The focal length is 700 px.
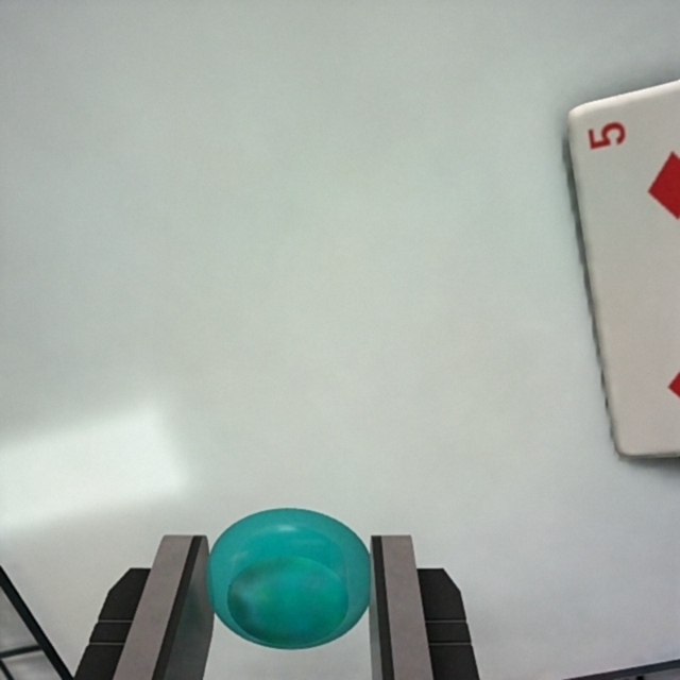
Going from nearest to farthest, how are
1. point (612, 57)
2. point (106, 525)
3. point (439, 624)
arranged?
point (439, 624) → point (612, 57) → point (106, 525)

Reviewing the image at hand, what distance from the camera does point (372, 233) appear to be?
149 mm

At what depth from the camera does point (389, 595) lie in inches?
4.08

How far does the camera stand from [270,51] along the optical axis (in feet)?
0.44

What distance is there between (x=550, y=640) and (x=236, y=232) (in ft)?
0.48

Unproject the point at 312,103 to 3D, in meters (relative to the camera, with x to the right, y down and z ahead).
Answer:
(-0.005, -0.047, 0.138)

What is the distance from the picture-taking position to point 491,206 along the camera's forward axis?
0.480 feet

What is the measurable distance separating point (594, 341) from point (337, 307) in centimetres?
5.9

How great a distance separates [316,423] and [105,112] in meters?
0.08

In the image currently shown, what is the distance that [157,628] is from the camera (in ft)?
0.32

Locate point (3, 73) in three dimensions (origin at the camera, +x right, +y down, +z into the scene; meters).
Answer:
(-0.065, -0.052, 0.136)

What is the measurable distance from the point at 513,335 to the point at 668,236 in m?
0.04

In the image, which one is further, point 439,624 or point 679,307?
point 679,307

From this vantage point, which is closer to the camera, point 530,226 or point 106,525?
point 530,226

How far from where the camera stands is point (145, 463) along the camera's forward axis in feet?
0.58

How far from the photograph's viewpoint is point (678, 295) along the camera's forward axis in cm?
14.8

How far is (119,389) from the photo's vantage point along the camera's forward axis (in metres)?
0.17
